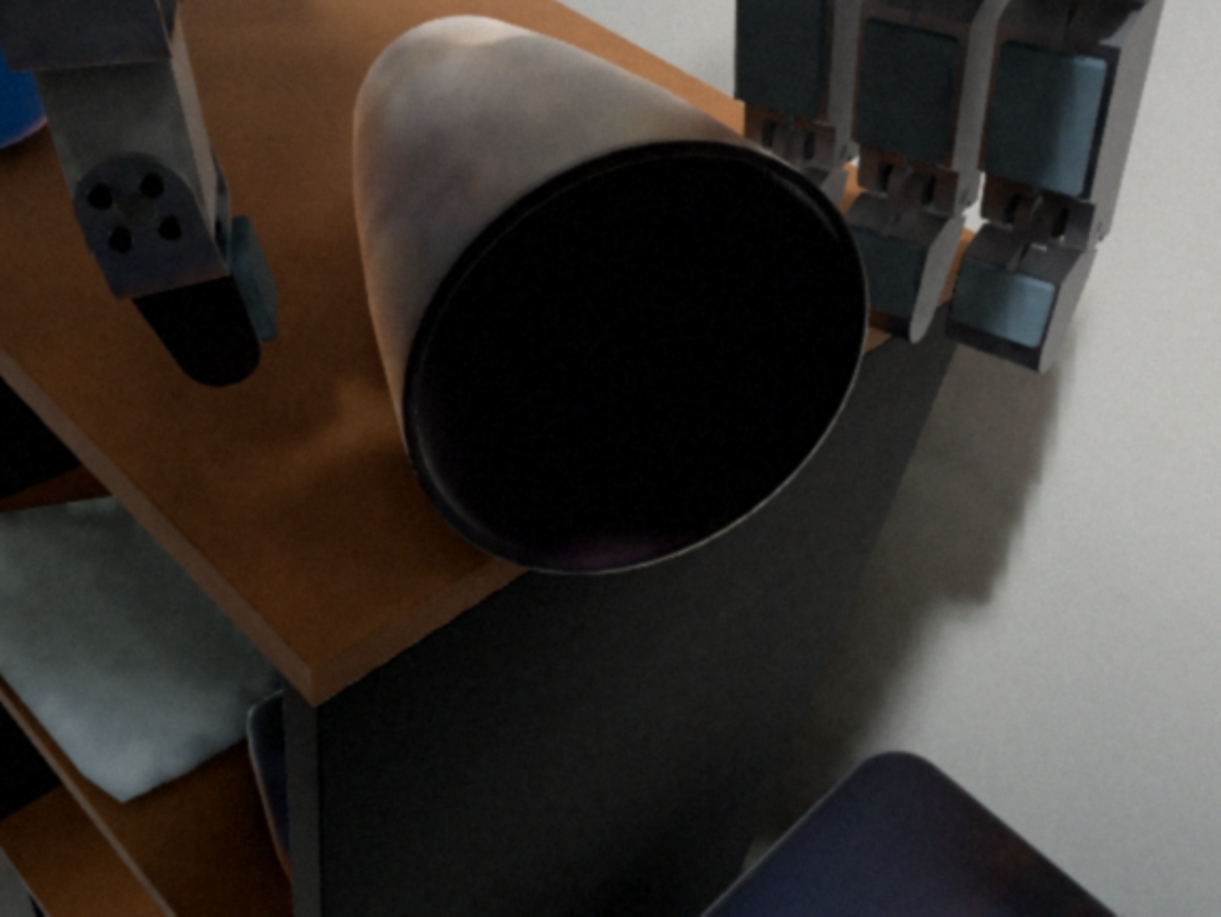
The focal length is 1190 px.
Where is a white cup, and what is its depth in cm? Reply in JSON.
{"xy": [581, 245], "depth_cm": 30.8}
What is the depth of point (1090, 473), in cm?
38.7
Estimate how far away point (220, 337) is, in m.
0.221
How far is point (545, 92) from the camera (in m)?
0.217
